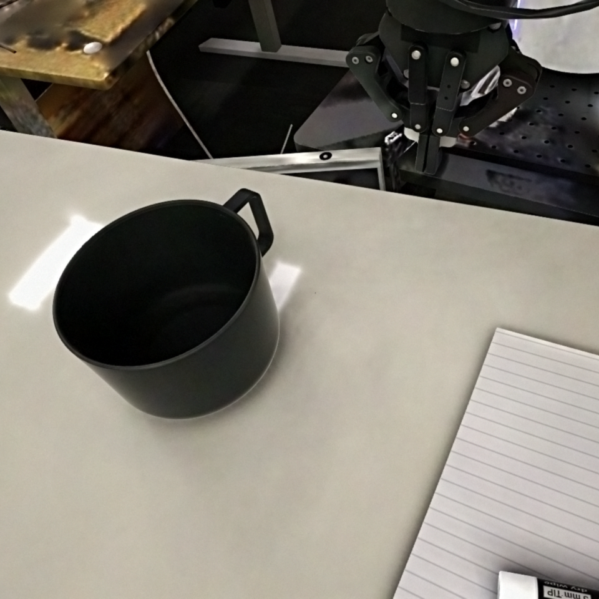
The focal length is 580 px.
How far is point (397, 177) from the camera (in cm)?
68.1
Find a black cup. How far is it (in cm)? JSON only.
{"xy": [174, 305], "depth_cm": 43.0}
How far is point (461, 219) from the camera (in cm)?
43.4
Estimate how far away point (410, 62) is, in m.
0.375
